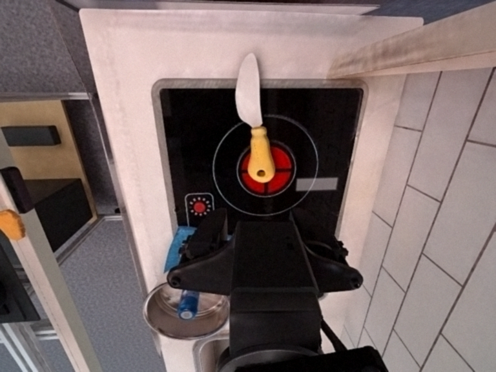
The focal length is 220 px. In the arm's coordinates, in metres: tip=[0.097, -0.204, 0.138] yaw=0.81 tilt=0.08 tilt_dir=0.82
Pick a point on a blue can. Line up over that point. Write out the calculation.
Blue can: at (186, 303)
Where the gripper would land: (250, 186)
Error right in the image: about -0.072 m
Error up in the image: about -0.118 m
Image right, in the arm's axes = (cos(yaw), sin(yaw)) = (cos(0.81), sin(0.81)) = (0.689, 0.724)
Image up, in the arm's axes = (-sin(yaw), cos(yaw)) = (-0.724, 0.689)
Move = error right * image right + error up * image up = -0.072 * (0.689, 0.724) + (-0.118) * (-0.724, 0.689) = (0.036, -0.133) m
Target = tip + move = (0.097, -0.204) + (0.036, -0.133) = (0.133, -0.337) m
Distance to move = sqrt(0.036^2 + (-0.133)^2) = 0.138 m
Lined up before moving (within 0.02 m)? 0.138 >= 0.02, so no
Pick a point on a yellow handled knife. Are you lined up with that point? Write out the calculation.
Yellow handled knife: at (257, 161)
Where the gripper would land: (250, 186)
Error right in the image: about 0.005 m
Error up in the image: about 0.032 m
Image right, in the arm's axes = (cos(yaw), sin(yaw)) = (cos(0.81), sin(0.81)) = (0.689, 0.724)
Image up, in the arm's axes = (-sin(yaw), cos(yaw)) = (-0.724, 0.689)
Move = error right * image right + error up * image up = 0.005 * (0.689, 0.724) + 0.032 * (-0.724, 0.689) = (-0.020, 0.026) m
Target = tip + move = (0.097, -0.204) + (-0.020, 0.026) = (0.077, -0.178) m
Distance to move = sqrt((-0.020)^2 + 0.026^2) = 0.033 m
Lined up (within 0.02 m)? 0.033 >= 0.02, so no
